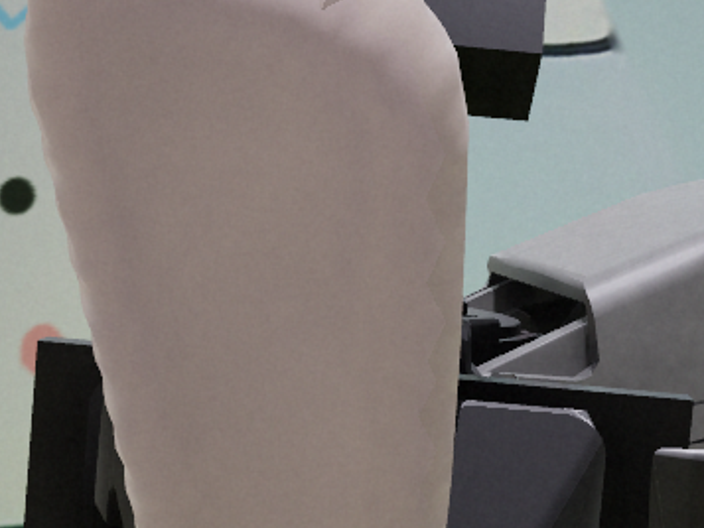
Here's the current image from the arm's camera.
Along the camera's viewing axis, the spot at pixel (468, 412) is 197 mm out.
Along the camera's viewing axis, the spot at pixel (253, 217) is 96 mm out.
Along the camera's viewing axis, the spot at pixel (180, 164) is 95 mm out.
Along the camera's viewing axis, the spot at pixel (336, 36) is 91 mm out.
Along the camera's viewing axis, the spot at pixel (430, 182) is 95 mm out.
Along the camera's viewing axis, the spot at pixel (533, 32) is 212 mm out.
